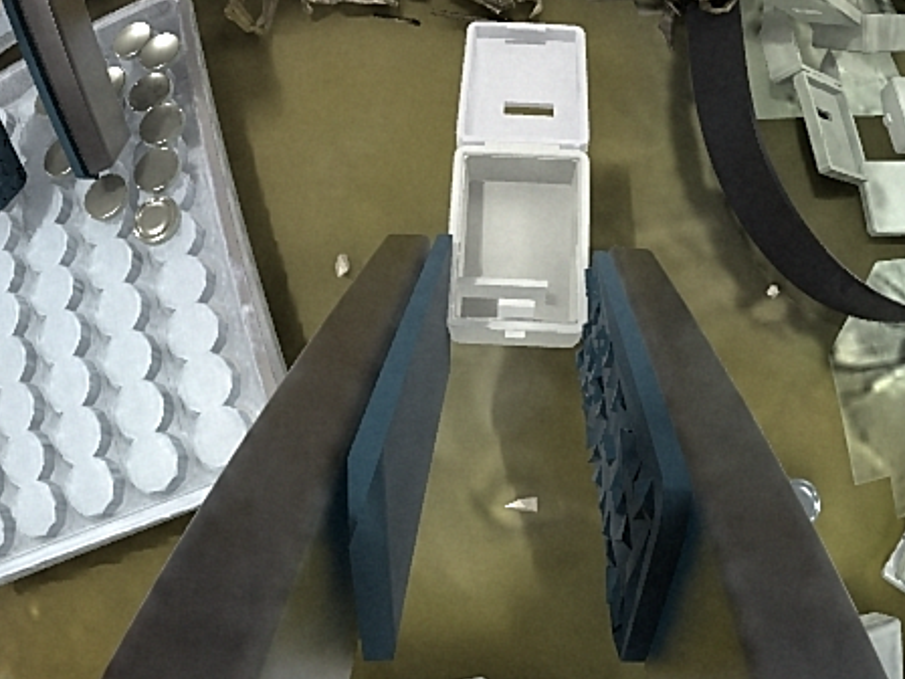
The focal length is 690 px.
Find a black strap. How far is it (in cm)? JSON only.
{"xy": [742, 166], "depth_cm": 13.3}
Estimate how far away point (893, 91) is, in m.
0.141
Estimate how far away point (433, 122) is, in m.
0.149
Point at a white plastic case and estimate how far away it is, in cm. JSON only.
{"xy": [510, 225], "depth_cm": 9.9}
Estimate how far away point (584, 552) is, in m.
0.140
